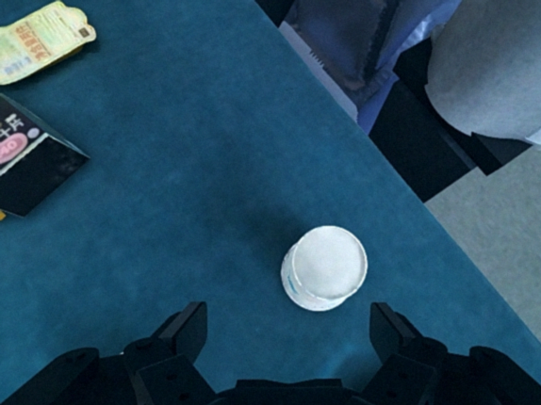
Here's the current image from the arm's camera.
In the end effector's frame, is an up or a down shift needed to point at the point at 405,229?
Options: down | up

up

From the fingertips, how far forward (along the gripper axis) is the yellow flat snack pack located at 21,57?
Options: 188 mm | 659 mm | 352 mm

188 mm

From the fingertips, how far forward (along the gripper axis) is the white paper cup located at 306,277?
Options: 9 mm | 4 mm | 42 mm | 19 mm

42 mm

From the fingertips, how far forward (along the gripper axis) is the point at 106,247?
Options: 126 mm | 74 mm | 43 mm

126 mm

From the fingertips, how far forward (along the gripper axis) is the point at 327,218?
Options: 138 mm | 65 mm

138 mm

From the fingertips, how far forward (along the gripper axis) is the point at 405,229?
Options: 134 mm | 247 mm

134 mm

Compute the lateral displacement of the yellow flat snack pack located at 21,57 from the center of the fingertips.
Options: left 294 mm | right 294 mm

left 294 mm

